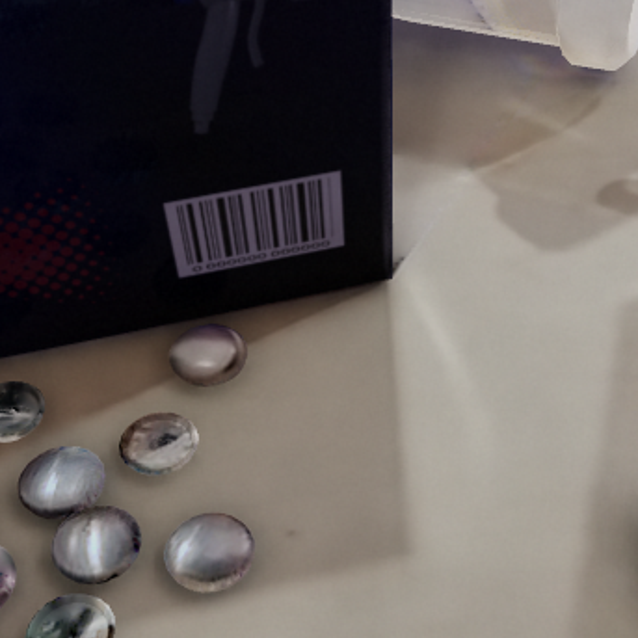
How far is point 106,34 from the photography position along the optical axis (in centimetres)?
25.6

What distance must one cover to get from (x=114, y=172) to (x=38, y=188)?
0.062 ft

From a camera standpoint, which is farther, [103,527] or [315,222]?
[315,222]

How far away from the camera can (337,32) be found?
26.9cm

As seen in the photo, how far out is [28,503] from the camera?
278 mm

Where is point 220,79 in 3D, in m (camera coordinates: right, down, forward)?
(-0.023, -0.057, 0.270)

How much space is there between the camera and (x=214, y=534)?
26.6 cm

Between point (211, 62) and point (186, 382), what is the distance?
8.7cm

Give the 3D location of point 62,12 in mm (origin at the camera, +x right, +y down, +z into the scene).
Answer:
(-55, -66, 250)

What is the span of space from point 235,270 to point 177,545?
0.275ft

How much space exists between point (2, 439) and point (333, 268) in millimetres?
102

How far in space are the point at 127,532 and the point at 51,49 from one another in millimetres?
113

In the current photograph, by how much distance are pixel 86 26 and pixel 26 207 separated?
0.051 metres

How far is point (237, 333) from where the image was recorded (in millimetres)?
314

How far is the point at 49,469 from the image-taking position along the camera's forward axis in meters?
0.282

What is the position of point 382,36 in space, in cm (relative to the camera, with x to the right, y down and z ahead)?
(1.5, -6.8, 27.2)

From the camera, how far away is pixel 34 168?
10.85 inches

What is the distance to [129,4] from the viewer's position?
252 mm

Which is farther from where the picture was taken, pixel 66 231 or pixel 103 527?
pixel 66 231

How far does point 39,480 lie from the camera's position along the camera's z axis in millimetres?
280
